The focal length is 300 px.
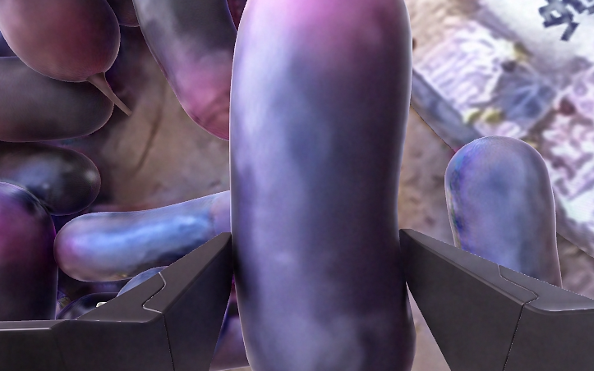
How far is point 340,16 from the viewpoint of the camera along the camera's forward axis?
0.07 metres

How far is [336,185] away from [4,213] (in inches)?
9.42

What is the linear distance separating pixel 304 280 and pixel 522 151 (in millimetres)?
153

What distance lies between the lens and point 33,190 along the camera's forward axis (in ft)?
0.74

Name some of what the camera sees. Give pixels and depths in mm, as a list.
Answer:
- purple radish (71,48): 180 mm

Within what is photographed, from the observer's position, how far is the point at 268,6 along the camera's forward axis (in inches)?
3.19

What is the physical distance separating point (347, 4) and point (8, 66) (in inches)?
10.35

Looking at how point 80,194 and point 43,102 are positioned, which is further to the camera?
point 80,194

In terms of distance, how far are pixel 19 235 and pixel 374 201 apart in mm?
245

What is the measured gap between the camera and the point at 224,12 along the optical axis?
0.20 m

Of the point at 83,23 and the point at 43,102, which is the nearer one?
the point at 83,23

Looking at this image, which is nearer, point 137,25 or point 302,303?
point 302,303

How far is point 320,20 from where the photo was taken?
7.6cm

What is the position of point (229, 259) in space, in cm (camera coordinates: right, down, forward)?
(-2.2, 2.4, 9.6)

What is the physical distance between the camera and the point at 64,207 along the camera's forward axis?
238mm

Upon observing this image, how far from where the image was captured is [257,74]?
82 millimetres

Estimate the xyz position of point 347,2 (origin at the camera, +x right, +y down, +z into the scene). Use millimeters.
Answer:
(13, -46, 76)

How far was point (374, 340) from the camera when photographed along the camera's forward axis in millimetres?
82
